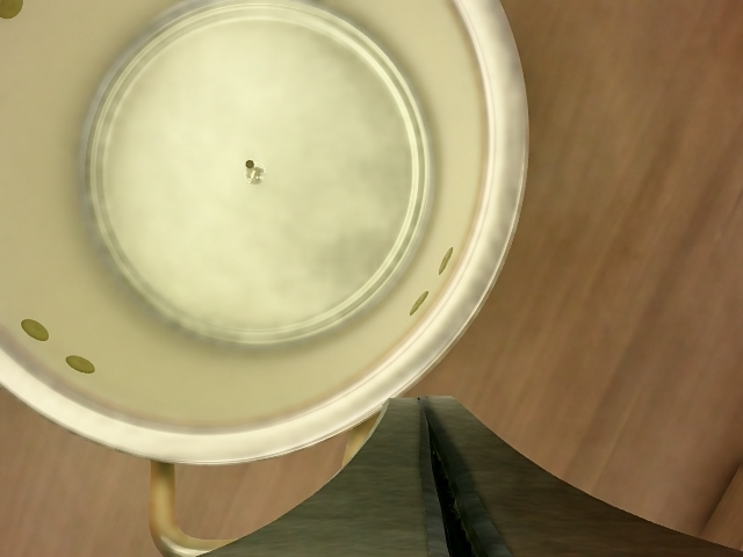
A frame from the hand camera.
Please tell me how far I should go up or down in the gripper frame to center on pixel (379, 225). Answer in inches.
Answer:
Estimate: 0.3 inches up.
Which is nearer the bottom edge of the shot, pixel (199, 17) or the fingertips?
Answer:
The fingertips are closer to the bottom edge than pixel (199, 17).
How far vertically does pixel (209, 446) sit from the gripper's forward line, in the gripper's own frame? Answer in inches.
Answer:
Jog 1.4 inches down.
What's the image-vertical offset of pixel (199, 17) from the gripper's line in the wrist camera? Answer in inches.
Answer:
Shift 3.1 inches up to line up.
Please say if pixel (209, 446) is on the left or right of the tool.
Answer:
left
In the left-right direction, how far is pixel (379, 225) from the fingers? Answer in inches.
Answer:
It's 0.2 inches left.
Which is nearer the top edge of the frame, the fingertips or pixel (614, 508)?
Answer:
The fingertips are nearer the top of the frame than pixel (614, 508).
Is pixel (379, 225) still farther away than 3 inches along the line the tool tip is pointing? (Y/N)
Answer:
Y
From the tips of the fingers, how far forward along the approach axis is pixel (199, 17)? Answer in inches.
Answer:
Approximately 6.3 inches.
